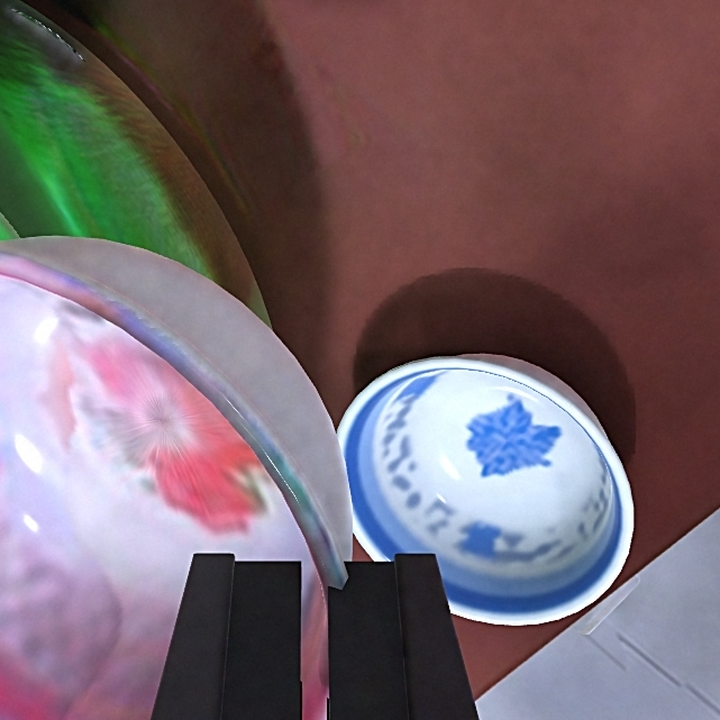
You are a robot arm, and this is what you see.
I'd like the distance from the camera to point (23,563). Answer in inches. 7.6 in.
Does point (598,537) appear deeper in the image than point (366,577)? Yes.
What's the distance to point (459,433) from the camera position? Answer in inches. 14.9 in.
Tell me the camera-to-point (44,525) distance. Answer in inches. 7.6 in.
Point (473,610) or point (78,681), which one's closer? Point (78,681).
